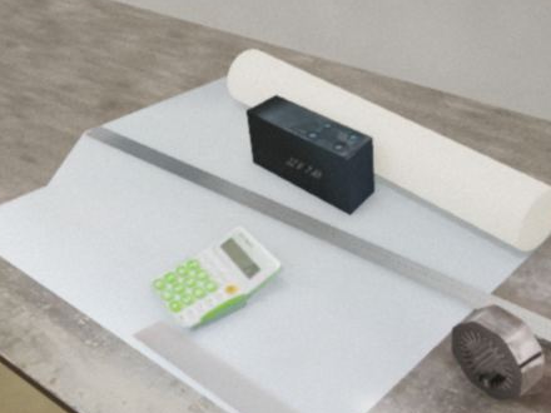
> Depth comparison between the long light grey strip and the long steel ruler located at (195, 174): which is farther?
The long steel ruler is farther.
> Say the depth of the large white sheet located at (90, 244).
1.31 meters or so.
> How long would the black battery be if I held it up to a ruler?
Best guess, 0.21 meters.
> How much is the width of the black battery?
Around 0.11 meters, I'd say.
